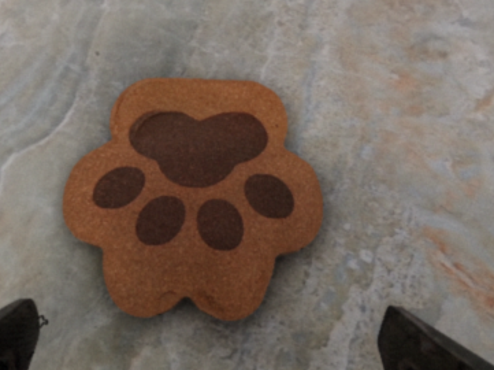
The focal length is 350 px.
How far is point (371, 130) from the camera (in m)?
0.182
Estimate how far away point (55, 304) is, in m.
0.147
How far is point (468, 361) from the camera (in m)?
0.067
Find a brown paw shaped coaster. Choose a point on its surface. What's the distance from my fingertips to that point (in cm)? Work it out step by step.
Where the fingertips would meet: at (207, 319), depth ≈ 9.5 cm
Brown paw shaped coaster: at (215, 181), depth ≈ 16.2 cm
Forward = object depth - fingertip depth = 16.2 - 9.5 = 6.7 cm
Right of the fingertips ≈ 0.2 cm
Down from the fingertips ≈ -3.8 cm
Straight-line distance = √(forward² + right² + down²) = √(6.7² + 0.2² + (-3.8)²) = 7.7 cm
